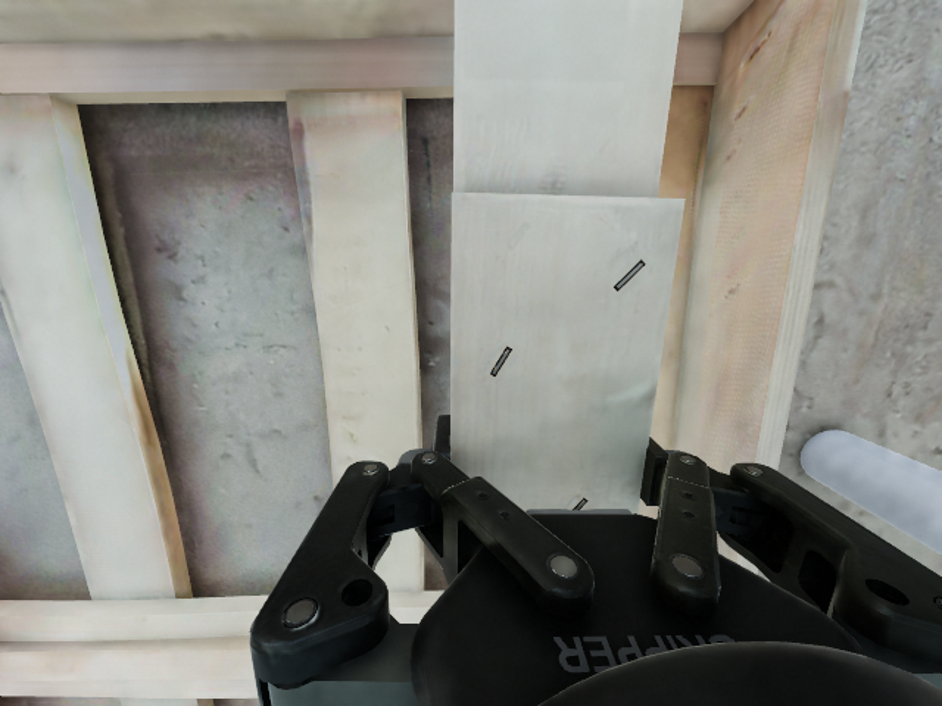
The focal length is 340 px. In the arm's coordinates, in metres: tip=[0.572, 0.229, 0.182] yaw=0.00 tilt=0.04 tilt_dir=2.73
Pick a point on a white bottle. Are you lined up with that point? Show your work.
White bottle: pixel (910, 486)
Where the gripper would land: (503, 354)
Offset right in the image ≈ 0.304 m
Offset up in the image ≈ -0.077 m
Image right, in the arm's axes = (cos(yaw), sin(yaw)) = (cos(0.00), sin(0.00)) = (1.000, 0.000)
Image up, in the arm's axes = (-sin(yaw), cos(yaw)) = (0.000, 1.000)
Move = offset right · image right + offset up · image up = 0.304 · (1.000, 0.000) + (-0.077) · (0.000, 1.000) = (0.304, -0.077) m
Goal = tip + move = (0.572, 0.229) + (0.304, -0.077) = (0.876, 0.152) m
Length of the move = √(0.304² + (-0.077)²) = 0.314 m
Lined up (within 0.02 m)? 0.314 ≥ 0.02, so no
